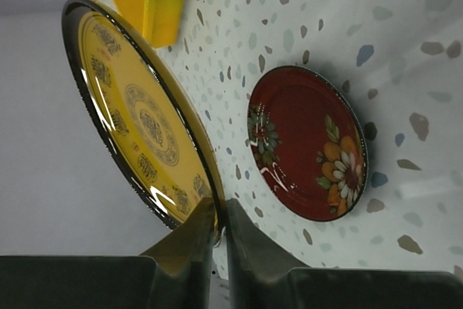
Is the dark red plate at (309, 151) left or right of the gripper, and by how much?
Maybe 8.7 centimetres right.
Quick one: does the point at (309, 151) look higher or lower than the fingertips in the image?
The point at (309, 151) is higher in the image.
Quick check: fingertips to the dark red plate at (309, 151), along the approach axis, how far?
12.6 centimetres along the approach axis.
